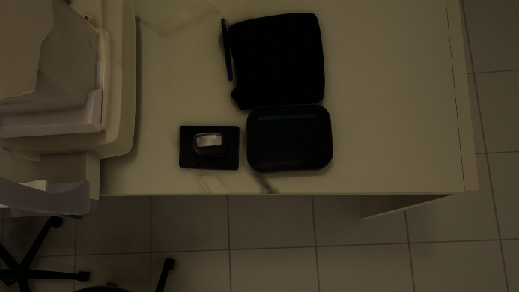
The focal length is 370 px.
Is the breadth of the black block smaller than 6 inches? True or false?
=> true
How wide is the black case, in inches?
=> about 6.5 inches
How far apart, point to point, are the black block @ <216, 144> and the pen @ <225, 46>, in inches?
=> about 10.0 inches
